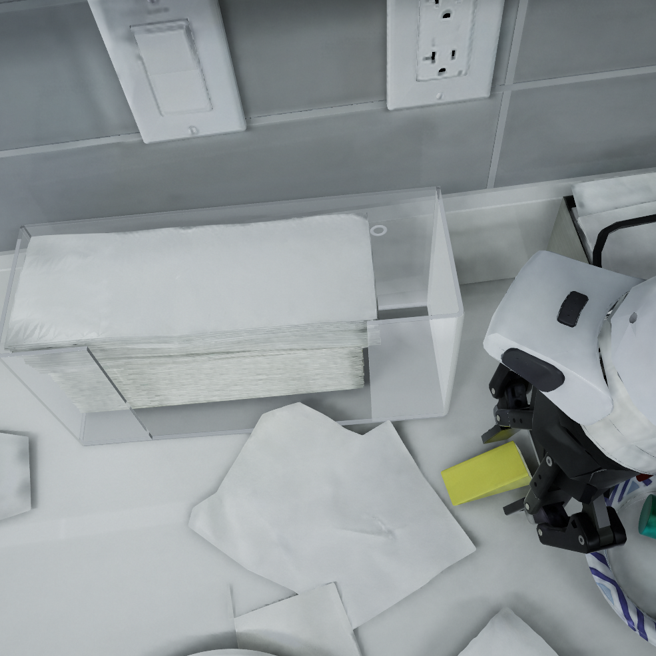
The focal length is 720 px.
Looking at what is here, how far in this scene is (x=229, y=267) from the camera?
485mm

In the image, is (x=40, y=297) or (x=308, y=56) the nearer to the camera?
(x=308, y=56)

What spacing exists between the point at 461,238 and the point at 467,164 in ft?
0.230

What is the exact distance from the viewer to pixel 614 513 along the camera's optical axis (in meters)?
0.433

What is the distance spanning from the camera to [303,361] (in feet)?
1.816

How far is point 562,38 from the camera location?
18.07 inches

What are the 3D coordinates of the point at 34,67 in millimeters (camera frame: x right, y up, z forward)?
(-178, 158, 436)

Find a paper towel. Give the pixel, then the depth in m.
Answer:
[318, 519], 0.551 m

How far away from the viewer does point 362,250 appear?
48.2cm

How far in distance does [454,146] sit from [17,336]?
33.3cm

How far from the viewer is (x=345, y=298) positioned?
0.475 meters

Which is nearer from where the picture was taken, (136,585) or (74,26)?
(74,26)

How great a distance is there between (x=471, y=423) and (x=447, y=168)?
0.205m

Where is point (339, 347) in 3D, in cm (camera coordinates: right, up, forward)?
(0.8, -1.3, 50.2)

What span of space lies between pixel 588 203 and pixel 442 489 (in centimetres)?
24.3

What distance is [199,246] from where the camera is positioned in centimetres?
49.3

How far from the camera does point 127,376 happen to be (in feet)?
1.827
